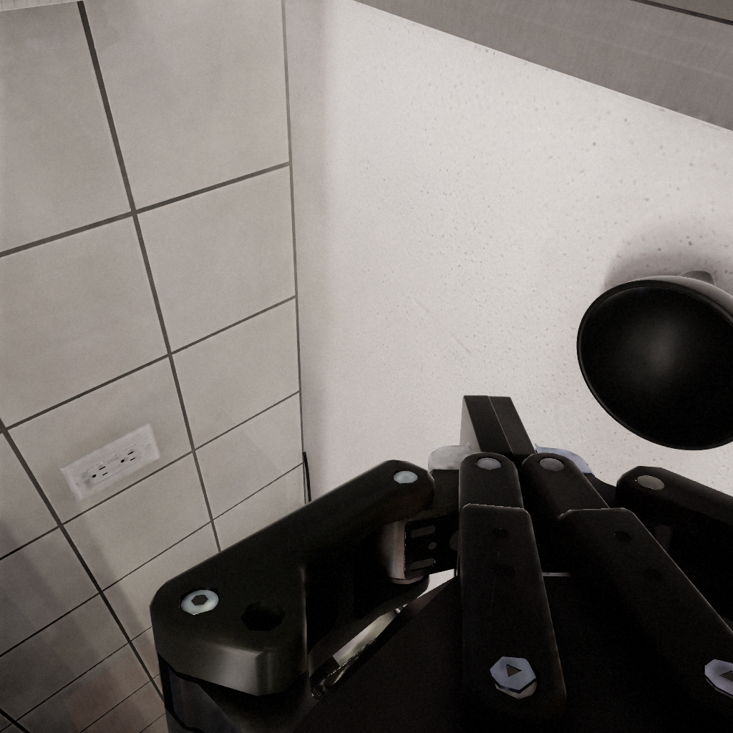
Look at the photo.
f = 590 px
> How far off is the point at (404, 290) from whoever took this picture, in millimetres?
656
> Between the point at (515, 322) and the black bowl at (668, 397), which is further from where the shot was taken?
point at (515, 322)
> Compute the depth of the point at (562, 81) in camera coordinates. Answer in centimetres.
41.2
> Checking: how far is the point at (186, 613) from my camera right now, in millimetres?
82
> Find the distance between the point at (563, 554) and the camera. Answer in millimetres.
101
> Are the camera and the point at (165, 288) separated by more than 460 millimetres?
Yes.
